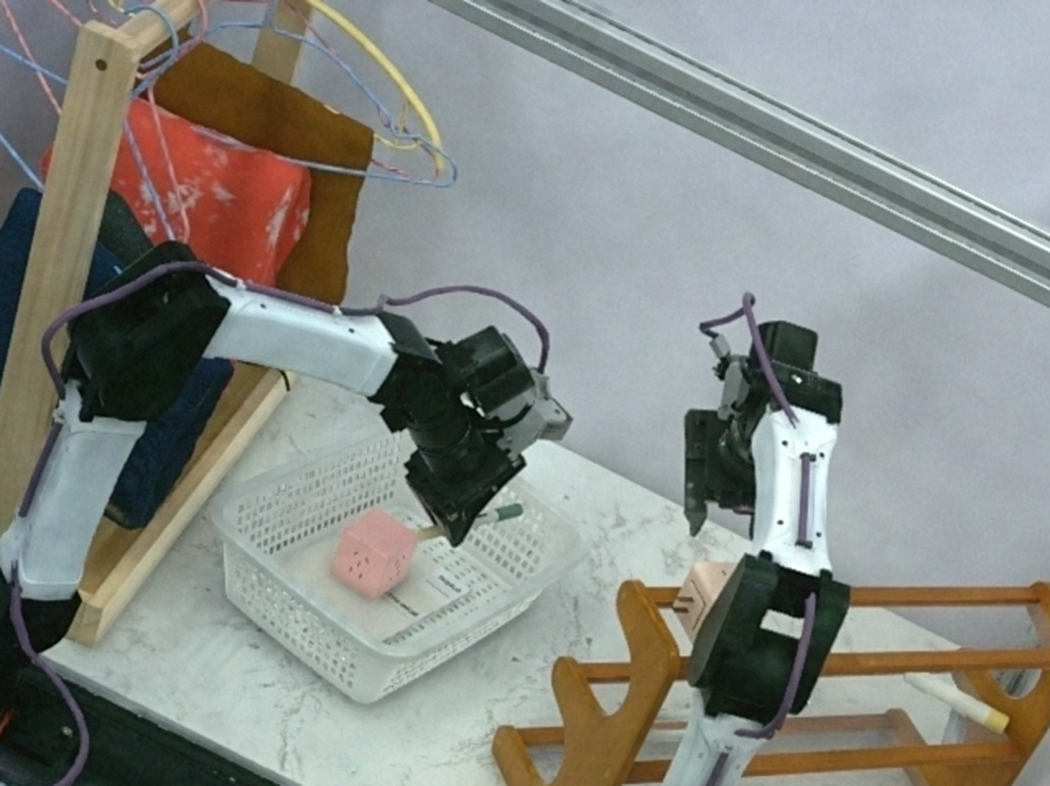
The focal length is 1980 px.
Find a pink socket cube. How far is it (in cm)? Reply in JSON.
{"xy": [380, 551], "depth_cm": 202.1}
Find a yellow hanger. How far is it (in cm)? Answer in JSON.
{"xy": [425, 119], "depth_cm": 199.0}
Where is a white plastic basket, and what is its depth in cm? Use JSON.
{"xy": [463, 632], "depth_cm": 191.9}
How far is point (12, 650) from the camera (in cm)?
168.0
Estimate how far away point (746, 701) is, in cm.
158.7
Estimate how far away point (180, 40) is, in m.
1.998
